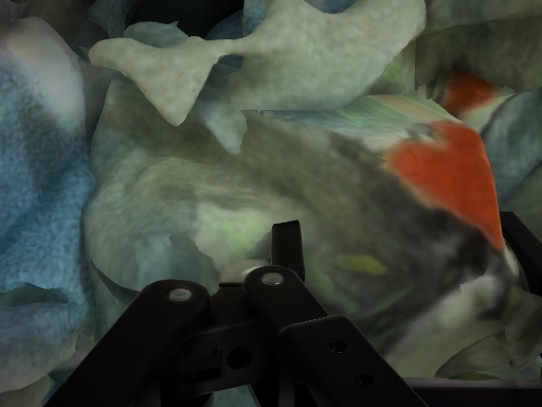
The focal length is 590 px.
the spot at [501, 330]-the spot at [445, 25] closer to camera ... spot at [501, 330]
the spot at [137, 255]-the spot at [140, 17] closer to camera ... spot at [137, 255]
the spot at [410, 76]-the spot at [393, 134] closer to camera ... spot at [393, 134]
